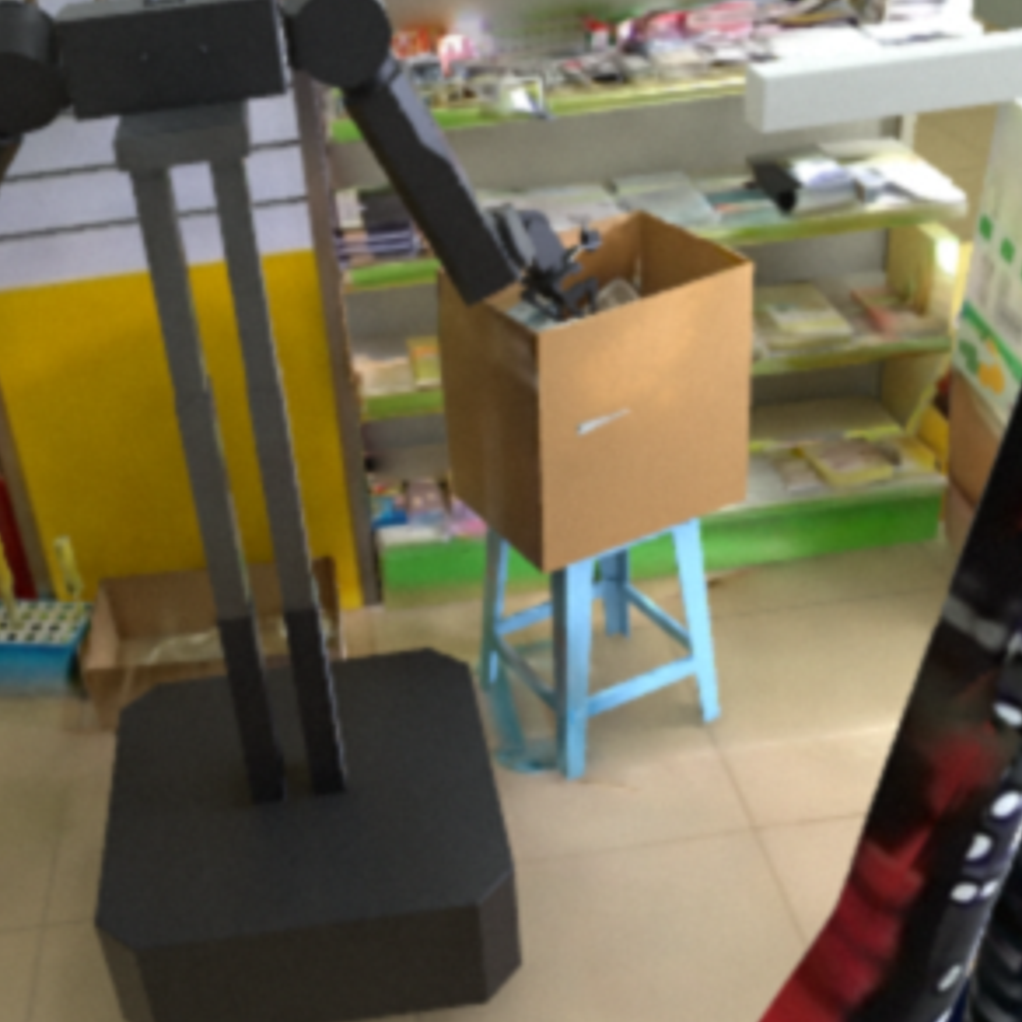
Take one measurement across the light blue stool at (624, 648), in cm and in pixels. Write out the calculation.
True size: about 43.3 cm
Opposite edges: (480, 654), (710, 646)
Apparent size = sqrt((710 - 480)^2 + (654 - 646)^2) = 230 px
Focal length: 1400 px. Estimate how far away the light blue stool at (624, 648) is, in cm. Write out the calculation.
Distance = focal length * true size / apparent size = 1400 * 43.3 / 230 = 263.6 cm
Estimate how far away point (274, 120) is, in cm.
246.2
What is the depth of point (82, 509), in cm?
283.7
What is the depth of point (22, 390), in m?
2.690
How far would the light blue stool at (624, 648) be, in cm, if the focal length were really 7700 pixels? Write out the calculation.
Distance = focal length * true size / apparent size = 7700 * 43.3 / 230 = 1449.6 cm
